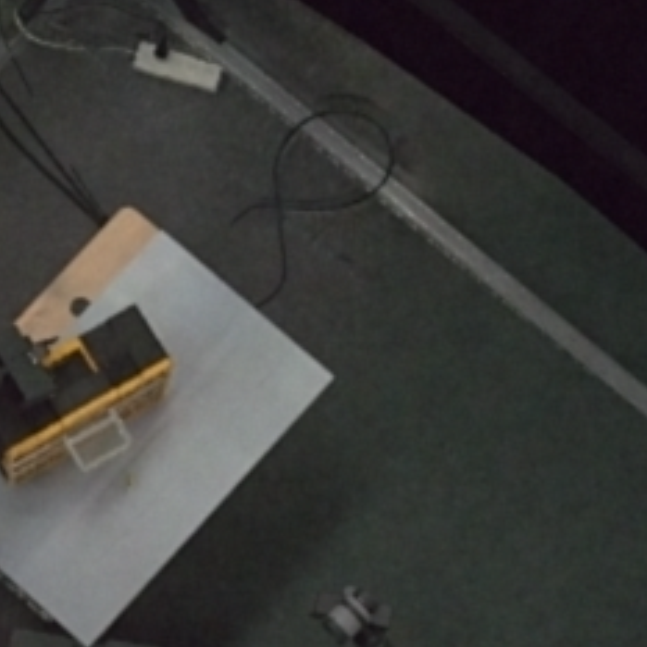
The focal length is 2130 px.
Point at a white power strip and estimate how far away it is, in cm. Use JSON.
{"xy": [167, 65], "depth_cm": 544.5}
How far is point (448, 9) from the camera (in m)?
4.35
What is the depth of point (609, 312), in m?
5.31
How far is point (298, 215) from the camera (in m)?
5.38
